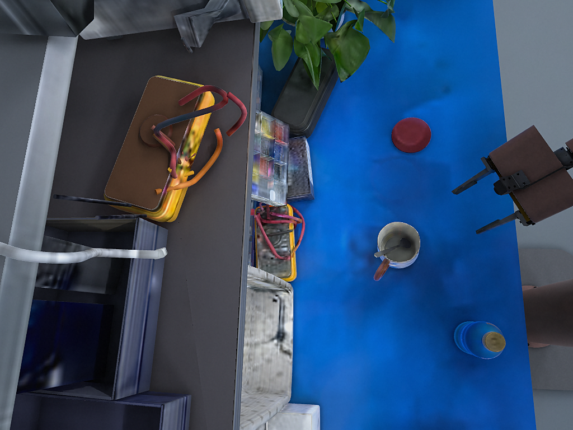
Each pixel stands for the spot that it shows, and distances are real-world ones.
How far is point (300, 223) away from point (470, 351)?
423 millimetres

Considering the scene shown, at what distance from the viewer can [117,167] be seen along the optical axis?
1.671ft

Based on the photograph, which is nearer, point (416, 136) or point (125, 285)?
point (125, 285)

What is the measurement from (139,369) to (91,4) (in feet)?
1.213

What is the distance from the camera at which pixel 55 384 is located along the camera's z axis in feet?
1.407

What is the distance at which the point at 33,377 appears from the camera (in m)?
0.402

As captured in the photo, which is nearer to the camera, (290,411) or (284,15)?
(290,411)

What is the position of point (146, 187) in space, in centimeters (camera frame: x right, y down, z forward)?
(-16.6, -3.2, 49.7)

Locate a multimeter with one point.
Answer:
(155, 138)

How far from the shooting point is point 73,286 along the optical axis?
456 millimetres

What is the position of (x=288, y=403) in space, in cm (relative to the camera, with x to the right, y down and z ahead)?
(0.4, 39.2, 87.3)

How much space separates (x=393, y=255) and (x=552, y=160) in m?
0.346

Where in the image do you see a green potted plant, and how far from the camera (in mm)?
(347, 52), 917 mm

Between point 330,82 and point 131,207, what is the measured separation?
64.1 centimetres

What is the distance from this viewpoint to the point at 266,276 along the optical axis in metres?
0.746

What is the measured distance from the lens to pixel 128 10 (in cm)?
55.0

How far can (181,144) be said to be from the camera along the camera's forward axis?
1.652 feet

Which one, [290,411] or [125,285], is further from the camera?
[290,411]

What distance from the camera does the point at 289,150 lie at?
0.968 meters
